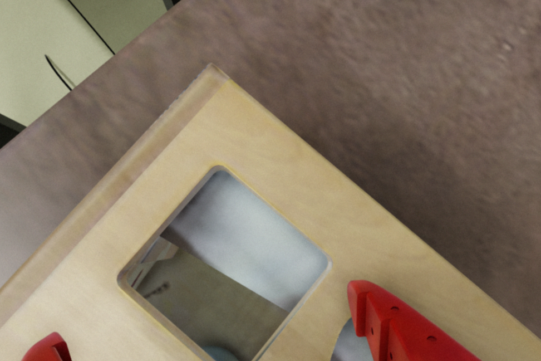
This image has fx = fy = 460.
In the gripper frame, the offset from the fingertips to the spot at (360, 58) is 6.8 cm to the right, 2.4 cm up and 19.2 cm forward.
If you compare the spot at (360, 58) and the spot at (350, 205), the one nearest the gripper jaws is the spot at (350, 205).
